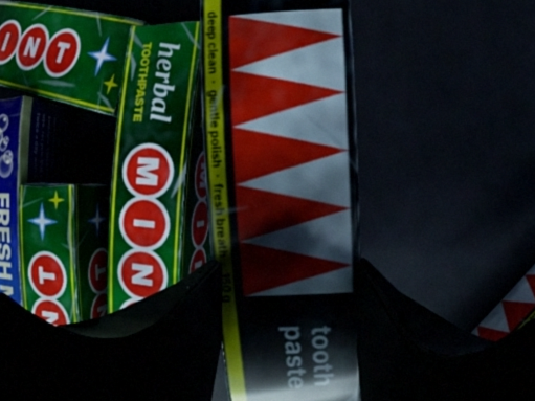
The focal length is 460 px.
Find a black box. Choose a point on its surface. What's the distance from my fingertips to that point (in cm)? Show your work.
Where the fingertips would meet: at (290, 251), depth ≈ 14.6 cm
Black box: at (272, 337), depth ≈ 14.0 cm
Forward = object depth - fingertip depth = 14.0 - 14.6 = -0.6 cm
Right of the fingertips ≈ -0.5 cm
Down from the fingertips ≈ 2.6 cm
Straight-line distance = sqrt(forward^2 + right^2 + down^2) = sqrt((-0.6)^2 + (-0.5)^2 + 2.6^2) = 2.7 cm
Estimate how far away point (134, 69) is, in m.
0.189
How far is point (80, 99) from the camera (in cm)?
20.6
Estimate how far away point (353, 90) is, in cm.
13.0
